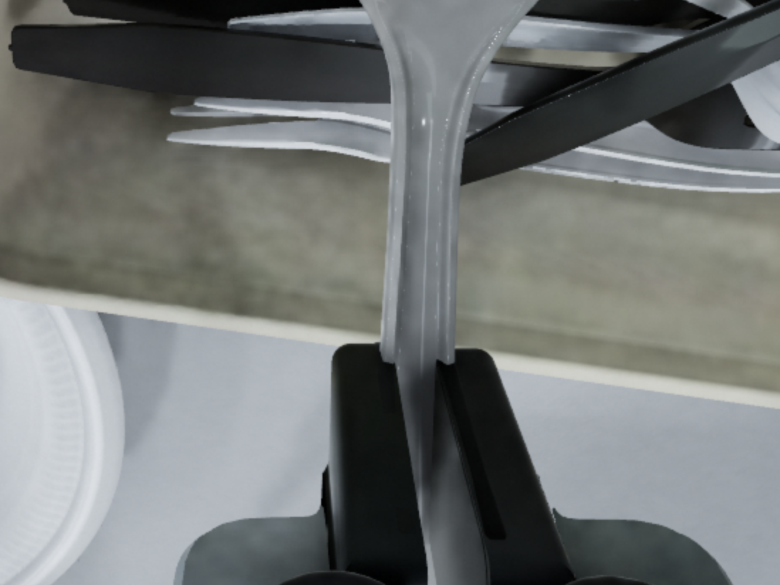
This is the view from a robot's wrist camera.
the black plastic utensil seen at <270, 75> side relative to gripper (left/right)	Left
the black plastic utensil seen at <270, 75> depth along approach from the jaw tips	7.4 cm
